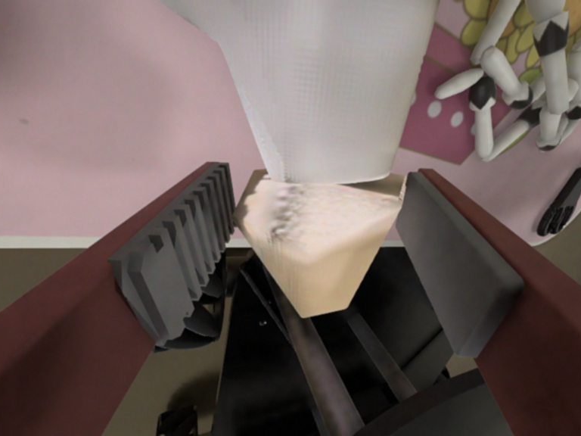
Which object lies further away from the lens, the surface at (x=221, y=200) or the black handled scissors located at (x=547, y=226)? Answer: The black handled scissors located at (x=547, y=226).
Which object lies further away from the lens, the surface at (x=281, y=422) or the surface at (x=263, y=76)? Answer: The surface at (x=281, y=422).
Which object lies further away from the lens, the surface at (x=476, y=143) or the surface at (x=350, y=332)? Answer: The surface at (x=350, y=332).
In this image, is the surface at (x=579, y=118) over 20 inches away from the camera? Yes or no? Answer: No.
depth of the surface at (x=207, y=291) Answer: 9.3 inches.
